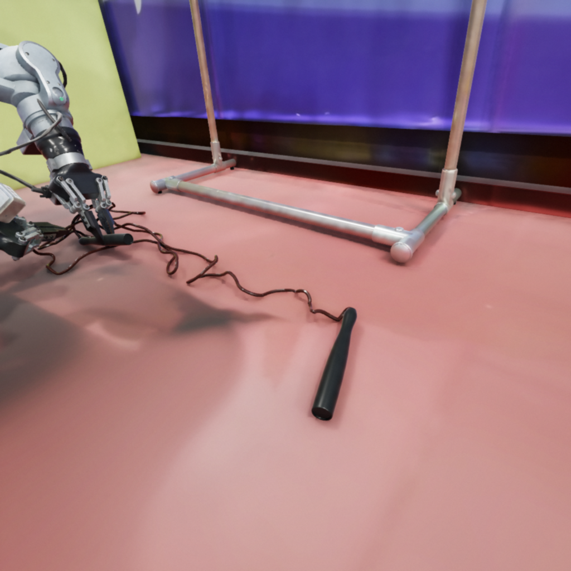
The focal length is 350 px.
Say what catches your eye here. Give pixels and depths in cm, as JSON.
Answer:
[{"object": "dark brown jump rope", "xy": [123, 226], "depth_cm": 62.3}, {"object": "silver tube rack", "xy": [401, 239], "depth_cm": 52.9}, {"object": "black handle", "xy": [342, 343], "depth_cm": 35.8}]

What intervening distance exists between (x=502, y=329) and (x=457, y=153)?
348mm

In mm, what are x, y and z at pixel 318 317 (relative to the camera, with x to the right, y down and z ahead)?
(41, 39, 433)

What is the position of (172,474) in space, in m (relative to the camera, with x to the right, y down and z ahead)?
(-0.090, 0.151, 0.277)

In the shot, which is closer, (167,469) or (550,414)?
(167,469)

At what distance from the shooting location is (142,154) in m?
1.331

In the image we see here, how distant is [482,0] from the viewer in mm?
490

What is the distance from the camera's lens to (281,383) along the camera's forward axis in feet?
1.140

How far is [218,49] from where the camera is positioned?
879mm

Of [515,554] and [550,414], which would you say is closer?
[515,554]

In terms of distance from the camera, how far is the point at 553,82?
53.3 cm

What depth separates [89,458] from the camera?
293mm

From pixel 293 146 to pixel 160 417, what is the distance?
834 mm

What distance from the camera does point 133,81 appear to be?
115.2cm

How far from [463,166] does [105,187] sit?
2.330ft

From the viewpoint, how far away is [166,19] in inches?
37.01

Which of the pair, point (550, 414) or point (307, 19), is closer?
point (550, 414)

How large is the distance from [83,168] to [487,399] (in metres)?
0.673
